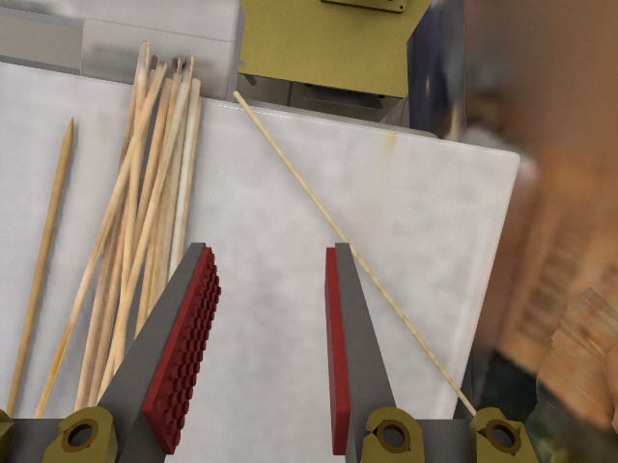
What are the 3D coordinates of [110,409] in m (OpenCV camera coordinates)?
(-0.041, 0.037, 0.074)

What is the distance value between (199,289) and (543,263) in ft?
0.682

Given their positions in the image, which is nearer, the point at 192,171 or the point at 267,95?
the point at 192,171

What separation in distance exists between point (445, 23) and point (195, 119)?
0.562 ft

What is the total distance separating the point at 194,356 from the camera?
0.100 m

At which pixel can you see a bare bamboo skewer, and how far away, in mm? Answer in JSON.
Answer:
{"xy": [32, 313], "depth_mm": 194}

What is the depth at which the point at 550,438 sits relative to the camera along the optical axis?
0.685 ft

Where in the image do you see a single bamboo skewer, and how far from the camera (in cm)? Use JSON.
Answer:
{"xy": [236, 95], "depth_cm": 17.5}

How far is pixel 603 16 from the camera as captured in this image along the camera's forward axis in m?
0.200

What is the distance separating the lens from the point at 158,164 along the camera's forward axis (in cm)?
18.0

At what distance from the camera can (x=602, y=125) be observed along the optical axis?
207 millimetres

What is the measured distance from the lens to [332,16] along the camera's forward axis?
745mm

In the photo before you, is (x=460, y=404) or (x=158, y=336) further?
(x=460, y=404)

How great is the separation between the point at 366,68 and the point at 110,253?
0.708m

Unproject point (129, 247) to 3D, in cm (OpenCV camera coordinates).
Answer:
(-8.9, 0.8, 18.0)

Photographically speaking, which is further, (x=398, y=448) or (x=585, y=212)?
(x=585, y=212)

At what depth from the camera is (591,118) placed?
20.7 cm

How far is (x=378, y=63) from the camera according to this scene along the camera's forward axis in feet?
2.474

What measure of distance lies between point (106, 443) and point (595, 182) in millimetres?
261
